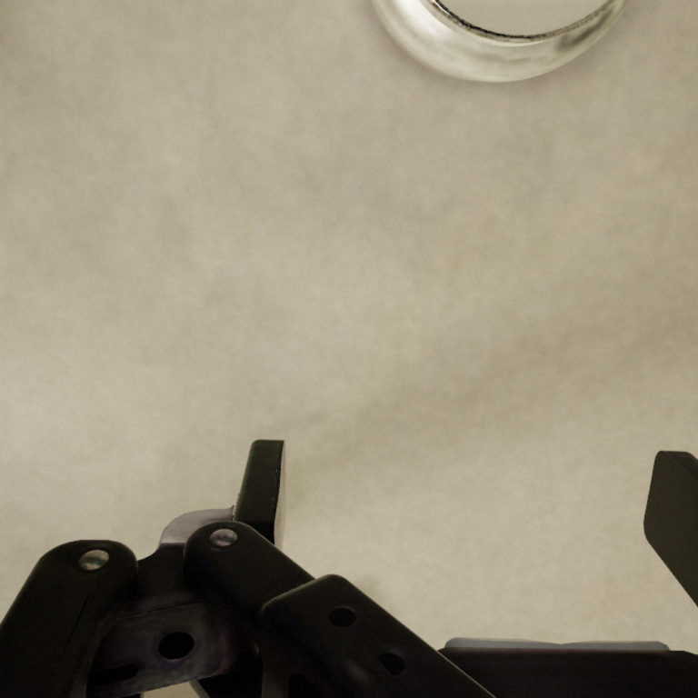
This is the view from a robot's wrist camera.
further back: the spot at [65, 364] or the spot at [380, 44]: the spot at [65, 364]
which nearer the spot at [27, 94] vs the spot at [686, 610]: the spot at [27, 94]
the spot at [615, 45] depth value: 9.0in
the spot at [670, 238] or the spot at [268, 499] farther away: the spot at [670, 238]
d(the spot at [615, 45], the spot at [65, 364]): 8.8in
